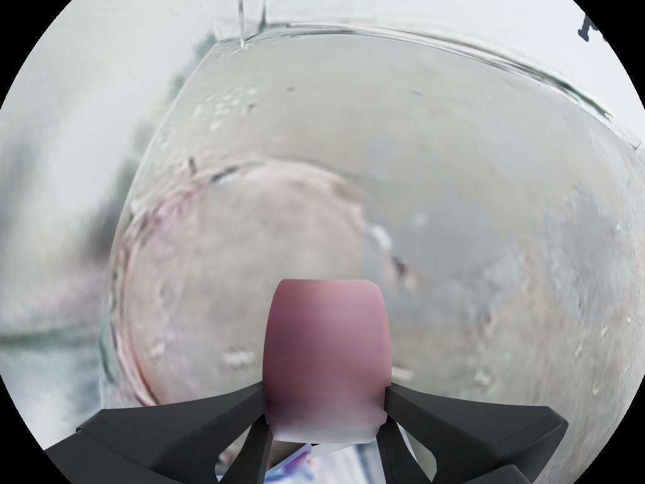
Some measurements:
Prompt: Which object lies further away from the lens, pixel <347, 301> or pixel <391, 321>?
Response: Between pixel <391, 321> and pixel <347, 301>, the one that lies farther from the camera is pixel <391, 321>.

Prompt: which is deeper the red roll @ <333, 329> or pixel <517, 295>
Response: Of the pair the red roll @ <333, 329> and pixel <517, 295>, the one farther out is pixel <517, 295>.

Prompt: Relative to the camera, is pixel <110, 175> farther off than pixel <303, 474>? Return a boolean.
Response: True

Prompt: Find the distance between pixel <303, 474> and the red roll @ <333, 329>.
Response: From pixel <303, 474> to the red roll @ <333, 329> it is 17.0 cm.

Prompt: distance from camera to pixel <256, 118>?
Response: The distance from the camera to pixel <256, 118> is 24.9 cm.

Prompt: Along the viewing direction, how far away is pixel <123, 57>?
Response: The z-distance from the camera to pixel <123, 57> is 15.3 cm.

